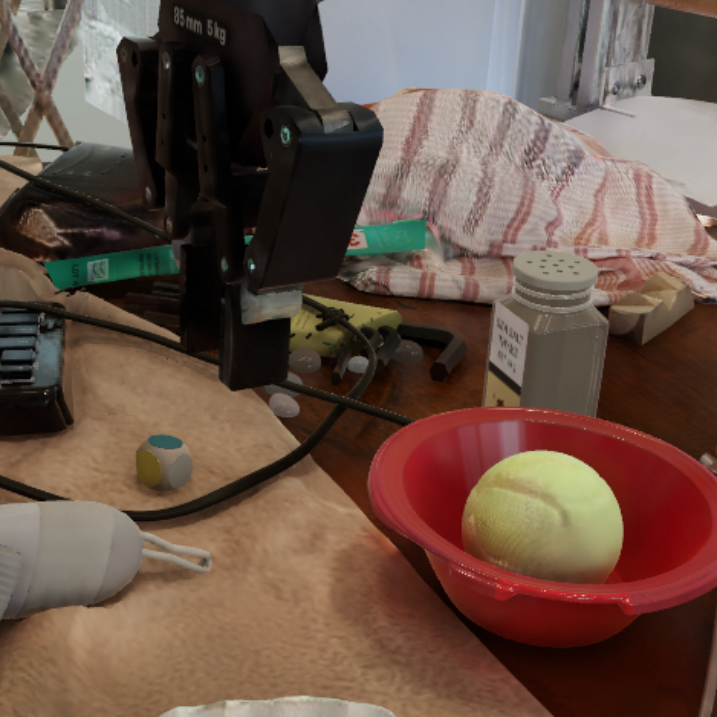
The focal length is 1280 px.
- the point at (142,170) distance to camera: 44 cm
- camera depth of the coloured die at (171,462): 56 cm
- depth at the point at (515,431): 56 cm
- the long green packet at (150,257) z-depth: 78 cm
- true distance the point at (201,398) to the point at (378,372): 10 cm
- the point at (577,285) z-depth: 56 cm
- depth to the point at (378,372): 69 cm
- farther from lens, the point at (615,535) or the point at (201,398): the point at (201,398)
